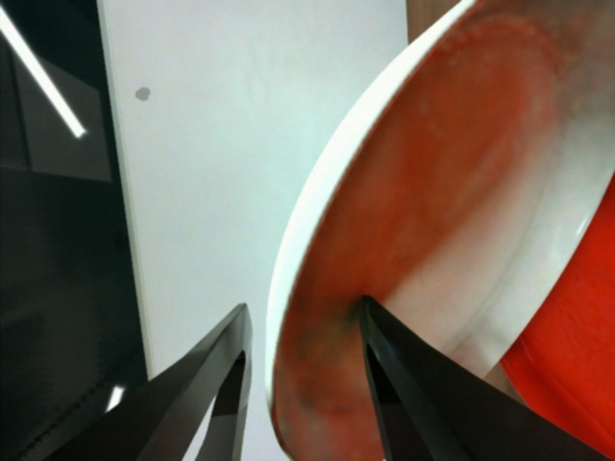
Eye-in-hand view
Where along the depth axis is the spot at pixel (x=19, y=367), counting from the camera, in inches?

About 15.2 in.

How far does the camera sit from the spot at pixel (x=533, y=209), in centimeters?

About 14.9 cm.

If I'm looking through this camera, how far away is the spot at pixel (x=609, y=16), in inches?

About 3.3 in.

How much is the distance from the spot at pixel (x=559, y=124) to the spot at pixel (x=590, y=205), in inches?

About 2.0 in.

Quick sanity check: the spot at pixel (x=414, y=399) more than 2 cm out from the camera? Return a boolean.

True

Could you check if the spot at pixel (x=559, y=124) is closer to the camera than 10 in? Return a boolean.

True

